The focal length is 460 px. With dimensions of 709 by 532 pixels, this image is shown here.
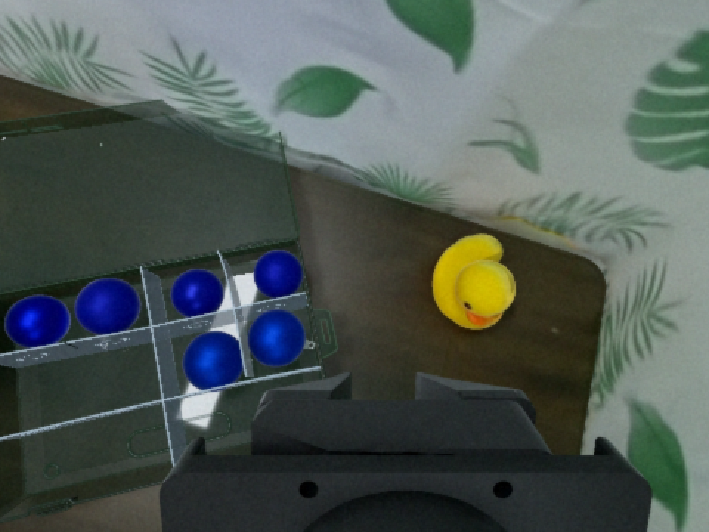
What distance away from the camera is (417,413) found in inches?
4.56

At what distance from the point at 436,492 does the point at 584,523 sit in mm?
32

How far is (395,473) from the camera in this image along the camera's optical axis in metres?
0.09

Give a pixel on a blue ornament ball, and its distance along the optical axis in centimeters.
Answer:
[34,311], 41.8 centimeters

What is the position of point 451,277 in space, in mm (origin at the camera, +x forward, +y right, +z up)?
(463, 98, -11)

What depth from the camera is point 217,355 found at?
0.41 m

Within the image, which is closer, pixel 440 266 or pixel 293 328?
pixel 293 328

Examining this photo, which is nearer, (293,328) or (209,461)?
(209,461)

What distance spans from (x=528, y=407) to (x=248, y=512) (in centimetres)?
7.4

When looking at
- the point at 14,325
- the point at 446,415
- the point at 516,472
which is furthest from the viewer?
the point at 14,325

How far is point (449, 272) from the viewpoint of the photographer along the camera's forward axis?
46.4cm

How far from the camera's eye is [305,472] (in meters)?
0.09

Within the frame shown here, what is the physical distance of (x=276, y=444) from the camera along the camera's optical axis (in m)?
0.11

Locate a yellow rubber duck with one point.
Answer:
(455, 280)

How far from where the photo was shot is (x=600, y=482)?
0.304ft

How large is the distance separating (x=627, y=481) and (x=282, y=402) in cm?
8.0

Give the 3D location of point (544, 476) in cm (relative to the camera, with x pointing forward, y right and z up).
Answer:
(9.3, 3.9, -4.3)

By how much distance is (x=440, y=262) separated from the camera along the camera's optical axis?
477mm
